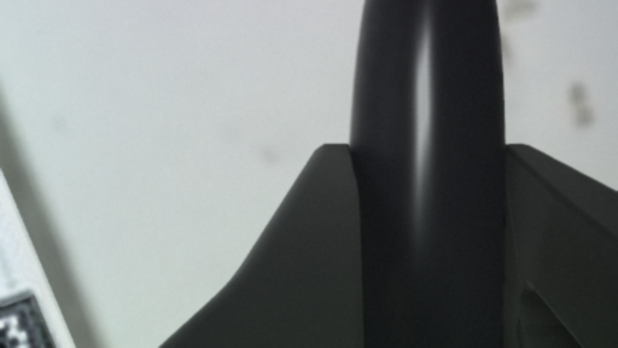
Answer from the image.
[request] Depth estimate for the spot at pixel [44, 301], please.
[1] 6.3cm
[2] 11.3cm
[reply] 2
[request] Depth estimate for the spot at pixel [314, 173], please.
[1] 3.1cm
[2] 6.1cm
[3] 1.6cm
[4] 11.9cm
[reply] 2
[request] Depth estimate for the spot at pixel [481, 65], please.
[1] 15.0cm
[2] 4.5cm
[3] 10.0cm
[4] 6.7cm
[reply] 4
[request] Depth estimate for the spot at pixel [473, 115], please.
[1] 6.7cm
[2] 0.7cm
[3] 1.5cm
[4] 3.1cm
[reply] 1
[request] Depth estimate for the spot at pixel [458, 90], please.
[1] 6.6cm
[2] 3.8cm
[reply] 1
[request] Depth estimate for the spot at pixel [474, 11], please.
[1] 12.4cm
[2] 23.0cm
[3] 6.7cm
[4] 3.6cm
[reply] 3
